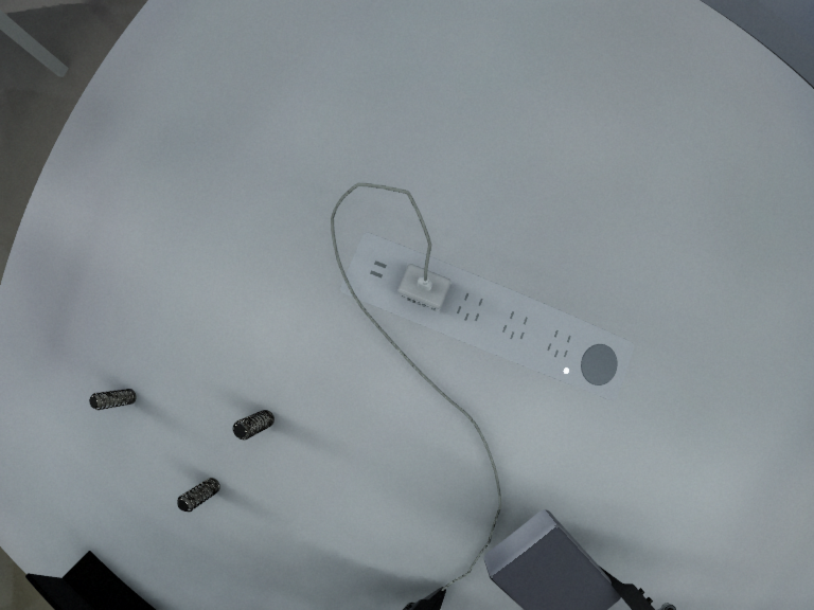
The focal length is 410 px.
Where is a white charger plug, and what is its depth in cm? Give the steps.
Position in the image: (435, 298)
Endpoints: (401, 278), (445, 296)
Size in pixels = sqrt((445 - 401)^2 + (296 - 278)^2) = 48 px
Actual size ≈ 3.6 cm
Distance = focal length * actual size / size in pixels = 410 * 3.6 / 48 = 30.8 cm
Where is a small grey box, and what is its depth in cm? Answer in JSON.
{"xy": [547, 573], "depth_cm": 22.3}
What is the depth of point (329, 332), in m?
0.343
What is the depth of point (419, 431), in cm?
33.3
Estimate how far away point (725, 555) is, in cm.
30.8
